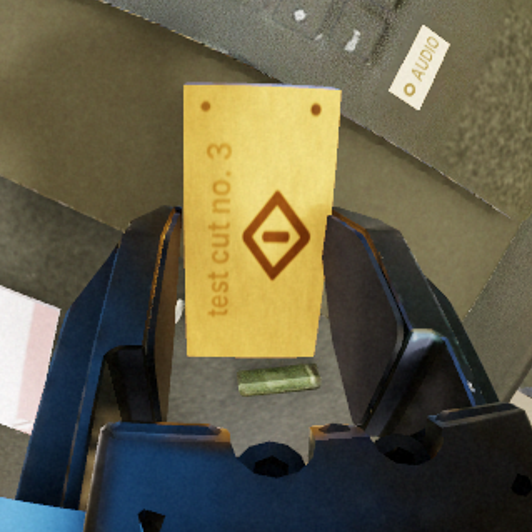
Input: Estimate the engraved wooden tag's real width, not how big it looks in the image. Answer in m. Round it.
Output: 0.03 m
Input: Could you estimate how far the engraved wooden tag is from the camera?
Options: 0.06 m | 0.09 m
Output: 0.09 m
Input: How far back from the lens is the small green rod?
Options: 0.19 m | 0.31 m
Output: 0.19 m
